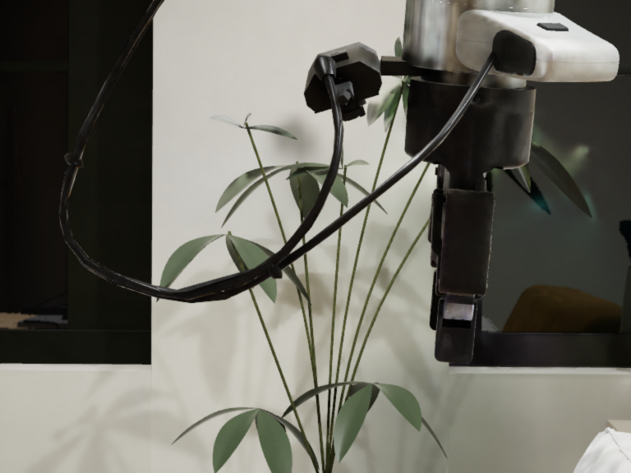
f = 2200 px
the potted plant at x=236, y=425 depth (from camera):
2.9m
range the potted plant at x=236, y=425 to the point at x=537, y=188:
0.7m
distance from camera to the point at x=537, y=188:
3.3m
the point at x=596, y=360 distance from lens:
3.3m
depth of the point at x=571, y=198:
3.0m
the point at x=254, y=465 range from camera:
3.2m
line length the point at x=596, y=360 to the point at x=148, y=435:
0.7m
